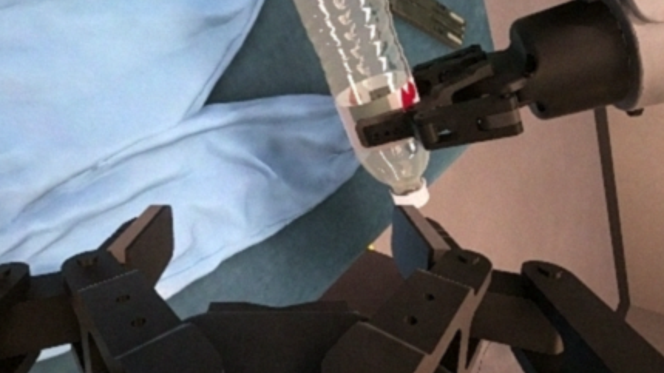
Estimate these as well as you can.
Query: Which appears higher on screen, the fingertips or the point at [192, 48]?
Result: In the picture, the point at [192, 48] appears higher than the fingertips.
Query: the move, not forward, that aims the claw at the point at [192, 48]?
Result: Shift it 9.8 cm left and 7.6 cm up.
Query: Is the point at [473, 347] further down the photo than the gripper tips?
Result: Yes.
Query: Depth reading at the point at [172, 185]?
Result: The point at [172, 185] sits about 38.4 cm away.
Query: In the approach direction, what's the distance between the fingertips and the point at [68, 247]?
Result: 16.0 cm.
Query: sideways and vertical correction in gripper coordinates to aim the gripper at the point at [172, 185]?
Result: The gripper should go 12.1 cm left and 6.4 cm down.
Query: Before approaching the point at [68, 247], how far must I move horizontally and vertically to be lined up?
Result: It needs 19.0 cm left and 9.5 cm down.
